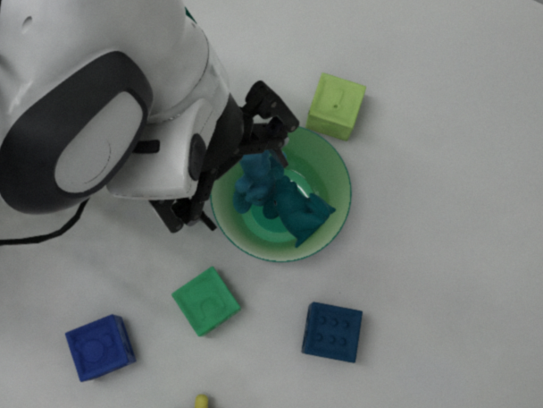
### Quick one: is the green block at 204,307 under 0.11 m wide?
Yes

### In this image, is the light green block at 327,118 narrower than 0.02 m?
No

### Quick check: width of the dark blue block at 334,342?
0.058 m

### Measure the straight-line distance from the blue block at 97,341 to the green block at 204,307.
0.117 m

